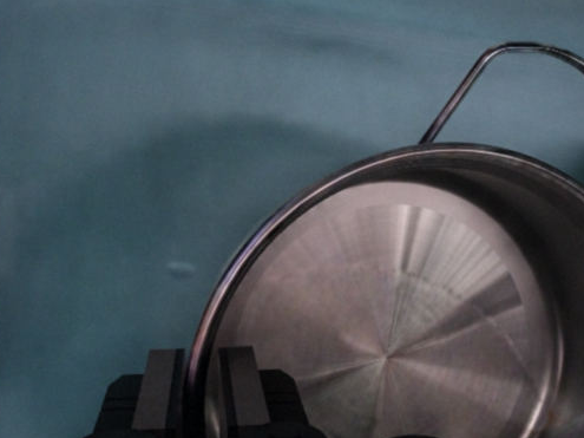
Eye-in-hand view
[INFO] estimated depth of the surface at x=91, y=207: 19.0 cm
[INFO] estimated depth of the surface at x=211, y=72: 19.2 cm
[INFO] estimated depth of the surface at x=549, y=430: 18.9 cm
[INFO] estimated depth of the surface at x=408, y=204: 17.7 cm
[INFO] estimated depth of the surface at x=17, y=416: 19.2 cm
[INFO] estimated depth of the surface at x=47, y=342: 19.1 cm
